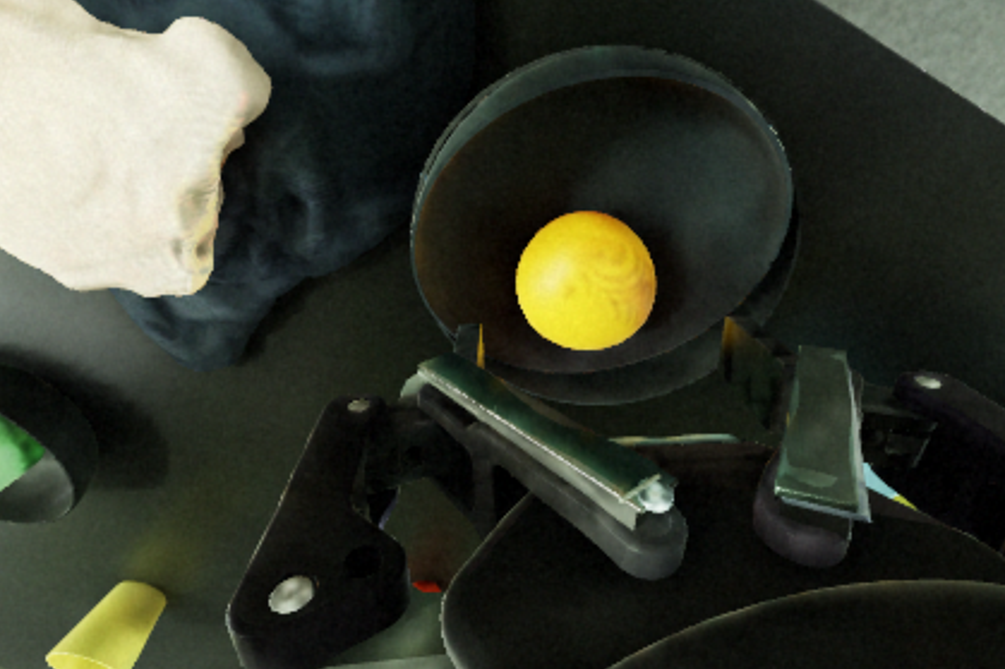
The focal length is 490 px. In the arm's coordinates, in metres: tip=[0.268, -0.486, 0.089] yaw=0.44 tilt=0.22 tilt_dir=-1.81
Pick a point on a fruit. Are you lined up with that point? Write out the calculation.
Fruit: at (608, 269)
Going straight down, the gripper lands at: (592, 267)
Gap right in the image ~ 0.006 m
Gap up in the image ~ -0.001 m
Image right, in the arm's axes = (cos(yaw), sin(yaw)) = (cos(0.44), sin(0.44)) = (0.905, 0.426)
Image up, in the arm's axes = (-sin(yaw), cos(yaw)) = (-0.426, 0.905)
Move = gap right * image right + gap up * image up = 0.006 * (0.905, 0.426) + (-0.001) * (-0.426, 0.905) = (0.006, 0.002) m
New position = tip + move = (0.268, -0.486) + (0.006, 0.002) = (0.274, -0.484) m
Distance to move = sqrt(0.006**2 + 0.002**2) = 0.006 m
Lined up (within 0.02 m)? 0.006 < 0.02, so yes
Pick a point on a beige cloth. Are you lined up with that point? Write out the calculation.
Beige cloth: at (80, 178)
Going straight down, the gripper lands at: (592, 267)
Gap right in the image ~ -0.190 m
Gap up in the image ~ 0.044 m
Image right, in the arm's axes = (cos(yaw), sin(yaw)) = (cos(0.44), sin(0.44)) = (0.905, 0.426)
Image up, in the arm's axes = (-sin(yaw), cos(yaw)) = (-0.426, 0.905)
Move = gap right * image right + gap up * image up = -0.190 * (0.905, 0.426) + 0.044 * (-0.426, 0.905) = (-0.191, -0.041) m
New position = tip + move = (0.268, -0.486) + (-0.191, -0.041) = (0.077, -0.527) m
Distance to move = sqrt((-0.191)**2 + (-0.041)**2) = 0.195 m
Lined up (within 0.02 m)? 0.195 >= 0.02, so no
